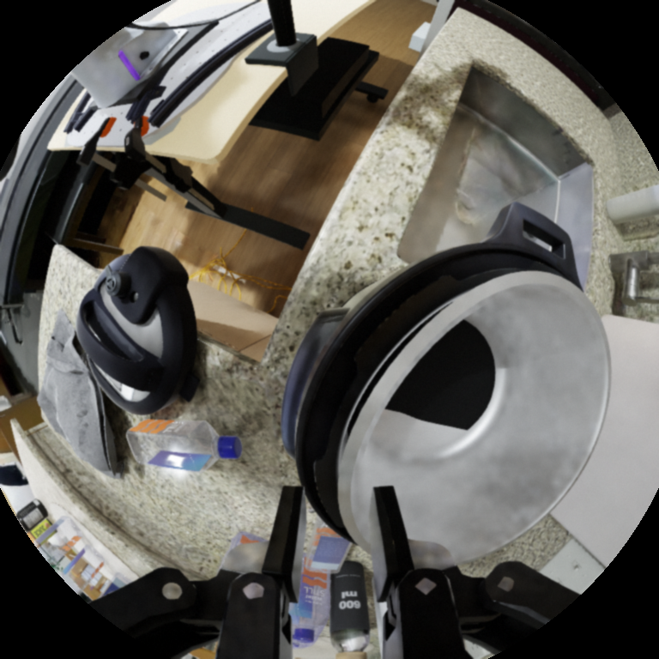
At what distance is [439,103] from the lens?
0.263 meters

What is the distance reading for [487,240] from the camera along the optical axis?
0.341 ft

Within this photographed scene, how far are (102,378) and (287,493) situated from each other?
1.232ft

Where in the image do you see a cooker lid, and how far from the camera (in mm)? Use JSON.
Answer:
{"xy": [131, 364], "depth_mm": 223}

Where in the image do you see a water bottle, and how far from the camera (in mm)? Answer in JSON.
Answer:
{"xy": [175, 438], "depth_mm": 260}

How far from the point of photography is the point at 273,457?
0.321 meters

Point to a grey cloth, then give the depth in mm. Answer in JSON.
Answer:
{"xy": [83, 410], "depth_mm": 280}

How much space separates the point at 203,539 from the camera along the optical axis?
34.8 centimetres

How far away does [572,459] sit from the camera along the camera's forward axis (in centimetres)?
10.8

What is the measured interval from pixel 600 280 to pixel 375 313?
557 millimetres

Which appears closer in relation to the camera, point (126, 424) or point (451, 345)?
point (451, 345)

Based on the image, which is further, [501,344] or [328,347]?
[501,344]

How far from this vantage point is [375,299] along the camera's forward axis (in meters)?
0.109

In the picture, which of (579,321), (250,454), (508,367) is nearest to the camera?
(579,321)

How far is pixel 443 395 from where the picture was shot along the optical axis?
0.228 metres

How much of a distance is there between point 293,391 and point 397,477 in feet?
0.489

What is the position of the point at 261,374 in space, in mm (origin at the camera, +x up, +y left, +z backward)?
(-57, 86, -308)

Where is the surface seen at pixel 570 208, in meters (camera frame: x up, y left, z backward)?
(0.299, -0.593, -0.364)

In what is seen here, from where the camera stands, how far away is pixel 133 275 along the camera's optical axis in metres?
0.238

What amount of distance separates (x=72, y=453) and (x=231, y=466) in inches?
20.24
